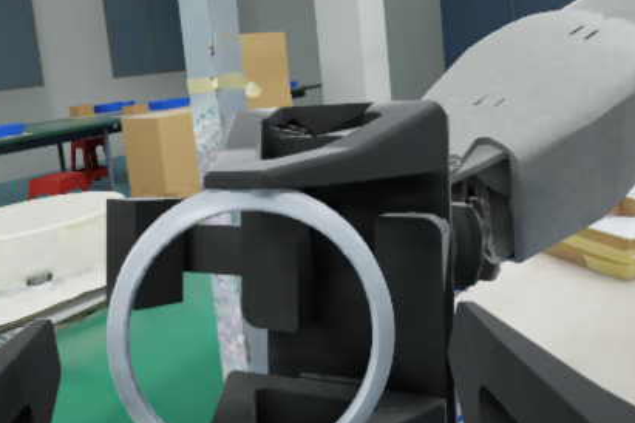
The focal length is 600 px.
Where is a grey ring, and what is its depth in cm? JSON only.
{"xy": [377, 377], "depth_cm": 11.8}
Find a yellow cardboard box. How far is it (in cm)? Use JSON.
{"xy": [601, 255], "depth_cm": 75.5}
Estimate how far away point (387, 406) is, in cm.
16.5
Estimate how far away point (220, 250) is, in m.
0.24
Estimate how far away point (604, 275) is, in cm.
74.7
